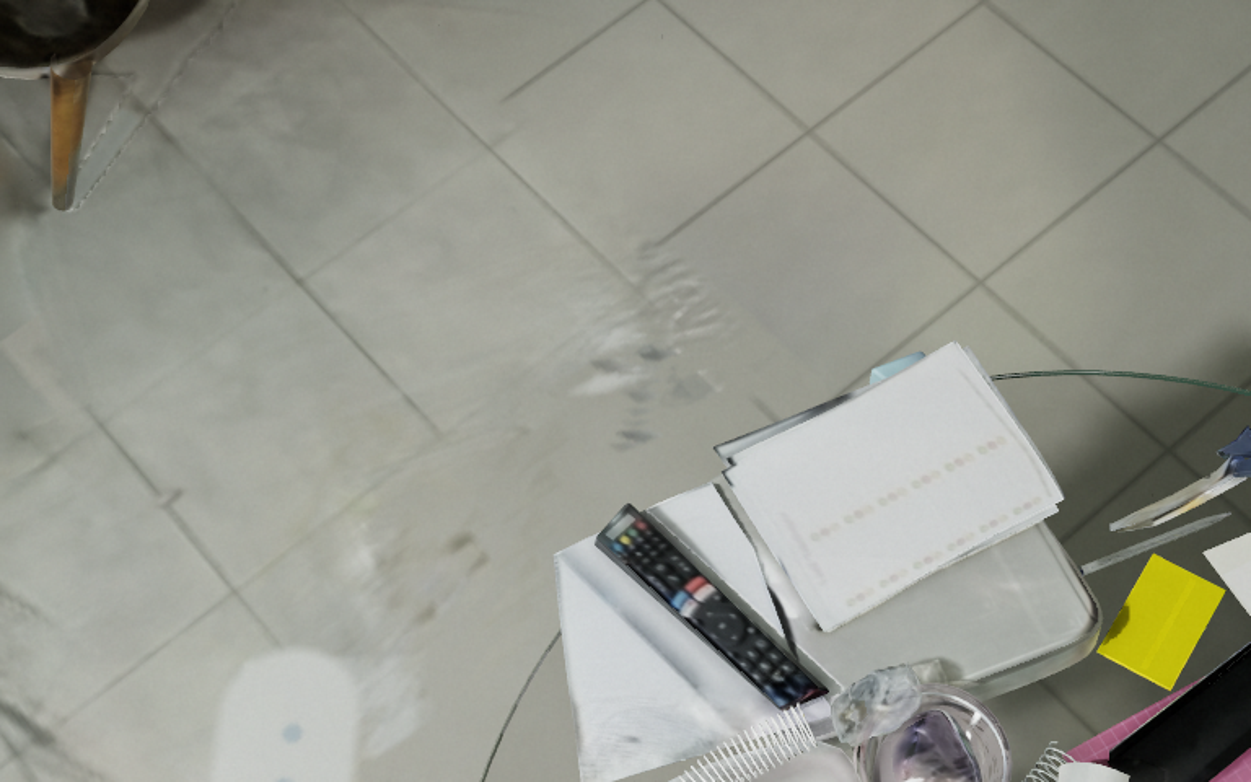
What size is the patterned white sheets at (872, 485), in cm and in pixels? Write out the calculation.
Real span ≈ 21.6 cm
Edges: (765, 541), (1013, 413)
Span in the image = √((1013 - 765)² + (541 - 413)²) = 279 px
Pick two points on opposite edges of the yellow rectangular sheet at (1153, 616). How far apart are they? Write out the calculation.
Real span ≈ 6.0 cm
Edges: (1125, 601), (1198, 641)
Span in the image = √((1198 - 1125)² + (641 - 601)²) = 83 px
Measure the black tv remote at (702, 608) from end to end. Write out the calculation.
Real span ≈ 20.1 cm
Edges: (609, 521), (803, 703)
Span in the image = √((803 - 609)² + (703 - 521)²) = 266 px
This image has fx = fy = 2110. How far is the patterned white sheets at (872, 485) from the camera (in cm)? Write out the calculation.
Depth = focal length · real span / span in the image = 2110 · 21.6 / 279 = 163.4 cm
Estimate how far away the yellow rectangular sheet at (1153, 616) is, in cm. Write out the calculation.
Depth = focal length · real span / span in the image = 2110 · 6.0 / 83 = 152.5 cm
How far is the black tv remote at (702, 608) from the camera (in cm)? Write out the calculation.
Depth = focal length · real span / span in the image = 2110 · 20.1 / 266 = 159.4 cm
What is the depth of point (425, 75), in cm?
282.3
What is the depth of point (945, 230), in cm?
263.7
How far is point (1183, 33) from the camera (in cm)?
275.4
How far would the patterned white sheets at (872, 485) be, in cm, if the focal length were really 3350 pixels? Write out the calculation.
Depth = focal length · real span / span in the image = 3350 · 21.6 / 279 = 259.4 cm
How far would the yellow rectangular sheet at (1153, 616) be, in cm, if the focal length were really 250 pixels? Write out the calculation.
Depth = focal length · real span / span in the image = 250 · 6.0 / 83 = 18.1 cm
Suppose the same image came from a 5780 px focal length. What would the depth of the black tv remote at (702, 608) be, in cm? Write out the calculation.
Depth = focal length · real span / span in the image = 5780 · 20.1 / 266 = 436.8 cm
